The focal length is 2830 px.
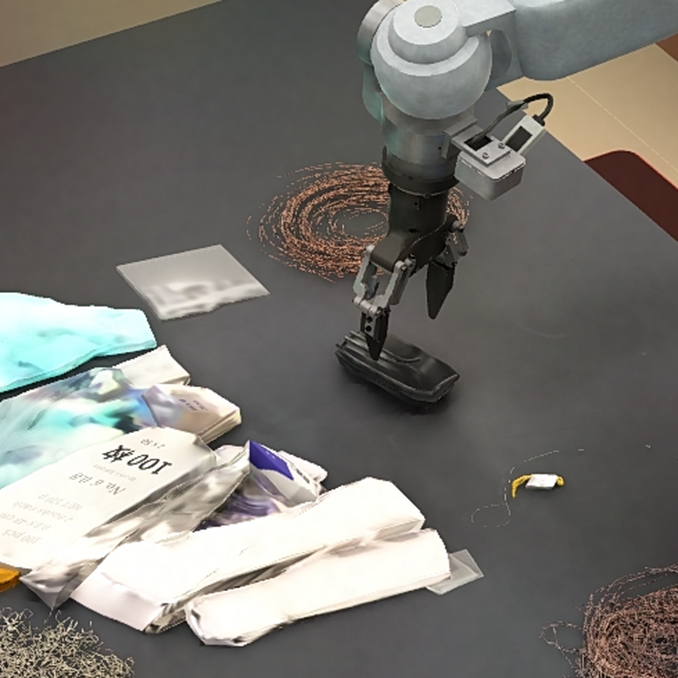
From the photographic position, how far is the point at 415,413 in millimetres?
2460

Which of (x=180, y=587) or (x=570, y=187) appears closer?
(x=180, y=587)

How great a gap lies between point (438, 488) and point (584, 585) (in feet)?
0.545

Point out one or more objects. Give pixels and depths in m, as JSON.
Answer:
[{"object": "long white packet", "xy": [212, 560], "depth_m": 2.271}, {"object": "turquoise bag", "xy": [20, 340], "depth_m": 2.528}, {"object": "black case", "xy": [401, 359], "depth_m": 2.482}, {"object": "clear plastic bag", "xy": [205, 275], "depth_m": 2.614}, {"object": "crumpled clear wrap", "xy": [154, 526], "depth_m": 2.304}]

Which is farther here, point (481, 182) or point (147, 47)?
point (147, 47)

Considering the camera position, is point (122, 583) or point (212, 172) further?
point (212, 172)

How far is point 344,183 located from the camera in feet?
8.995

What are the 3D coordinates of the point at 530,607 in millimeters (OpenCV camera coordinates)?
(153, 215, 2264)

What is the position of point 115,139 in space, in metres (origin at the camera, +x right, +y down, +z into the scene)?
(-0.221, -0.198, 2.803)

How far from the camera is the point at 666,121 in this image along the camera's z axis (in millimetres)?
4213

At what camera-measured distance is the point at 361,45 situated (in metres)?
2.269

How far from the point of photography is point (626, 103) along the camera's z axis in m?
4.252

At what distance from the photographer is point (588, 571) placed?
7.541 feet

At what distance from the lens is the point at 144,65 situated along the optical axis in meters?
2.912

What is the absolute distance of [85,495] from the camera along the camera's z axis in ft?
7.677

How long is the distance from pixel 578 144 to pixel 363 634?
79.48 inches

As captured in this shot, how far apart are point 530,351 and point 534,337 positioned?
0.021m

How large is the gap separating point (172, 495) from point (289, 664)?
0.661ft
